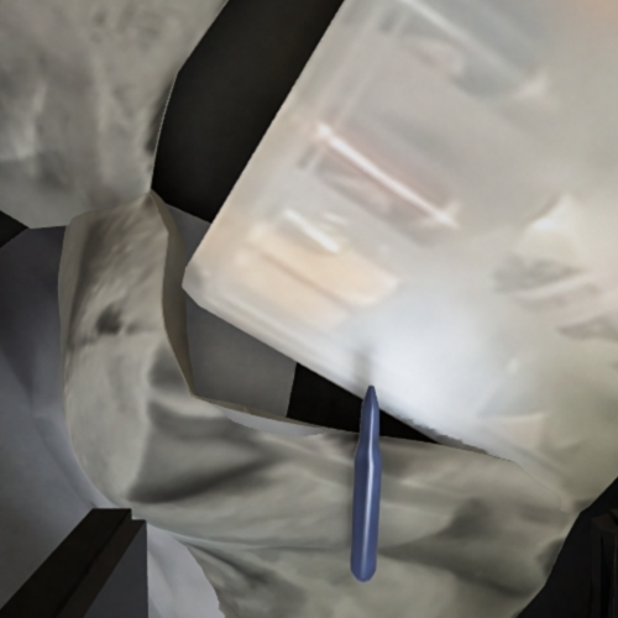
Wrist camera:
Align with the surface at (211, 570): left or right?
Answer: left
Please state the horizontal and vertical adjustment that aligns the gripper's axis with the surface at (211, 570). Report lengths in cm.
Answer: left by 5.6 and down by 8.5
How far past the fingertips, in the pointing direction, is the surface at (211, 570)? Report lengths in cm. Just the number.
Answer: 11.4
